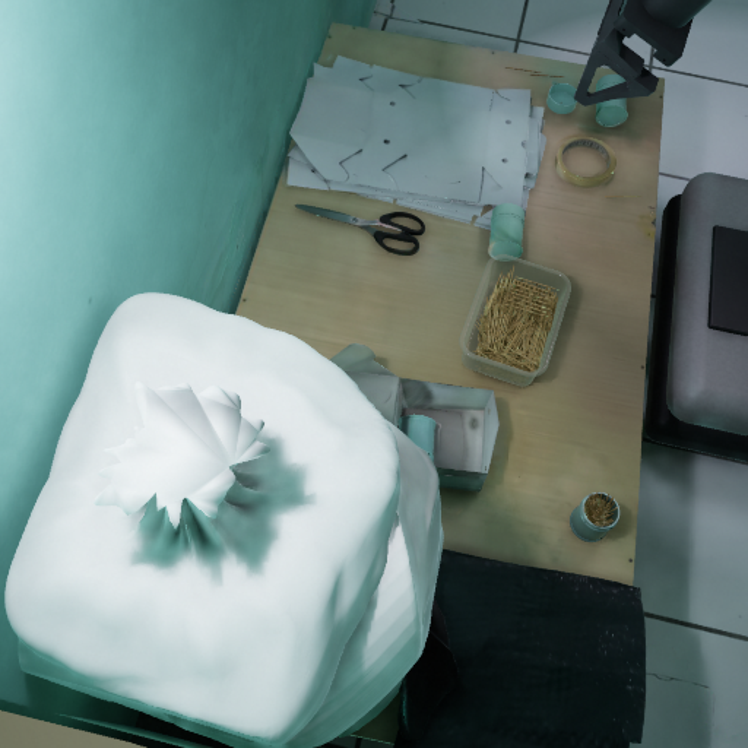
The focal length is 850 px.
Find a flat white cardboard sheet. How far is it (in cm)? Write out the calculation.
Position in the image: (330, 107)
Edges: (298, 111), (525, 149)
Apparent size = √((525 − 298)² + (149 − 111)²) = 230 px
Physical size ≈ 35.7 cm
Distance = focal length × physical size / apparent size = 850 × 35.7 / 230 = 131.9 cm
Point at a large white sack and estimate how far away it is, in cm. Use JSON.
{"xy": [170, 570], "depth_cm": 59.9}
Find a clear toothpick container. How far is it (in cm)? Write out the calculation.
Position in the image: (481, 363)
Edges: (494, 378), (533, 263)
Apparent size = √((533 − 494)² + (378 − 263)²) = 121 px
Physical size ≈ 17.2 cm
Distance = focal length × physical size / apparent size = 850 × 17.2 / 121 = 120.8 cm
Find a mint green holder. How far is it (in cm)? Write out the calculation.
Position in the image: (512, 216)
Edges: (491, 229), (522, 231)
Apparent size = √((522 − 491)² + (231 − 229)²) = 31 px
Physical size ≈ 4.5 cm
Distance = focal length × physical size / apparent size = 850 × 4.5 / 31 = 123.4 cm
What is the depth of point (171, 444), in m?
0.549
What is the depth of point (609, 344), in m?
1.183
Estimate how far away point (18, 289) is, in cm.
60.1
